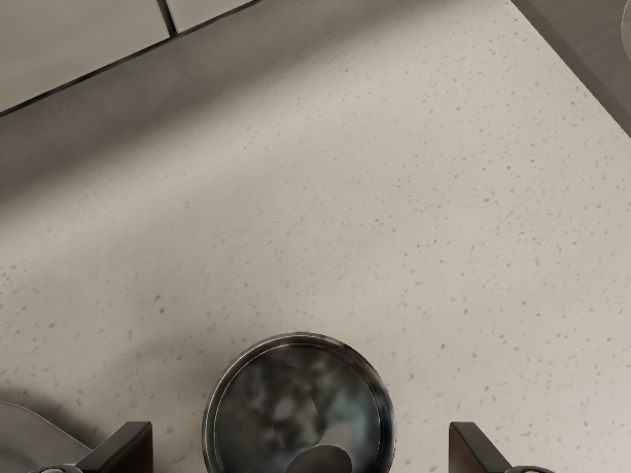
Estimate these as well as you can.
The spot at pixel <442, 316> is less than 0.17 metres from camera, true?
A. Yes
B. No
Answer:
B. No
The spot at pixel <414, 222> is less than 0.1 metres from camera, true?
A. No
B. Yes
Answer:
A. No
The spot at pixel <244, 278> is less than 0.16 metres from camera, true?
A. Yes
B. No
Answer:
B. No
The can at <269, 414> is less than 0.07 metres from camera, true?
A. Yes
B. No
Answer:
B. No
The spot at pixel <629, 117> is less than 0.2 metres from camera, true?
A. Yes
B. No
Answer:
B. No
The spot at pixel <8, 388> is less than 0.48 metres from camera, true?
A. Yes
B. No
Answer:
A. Yes
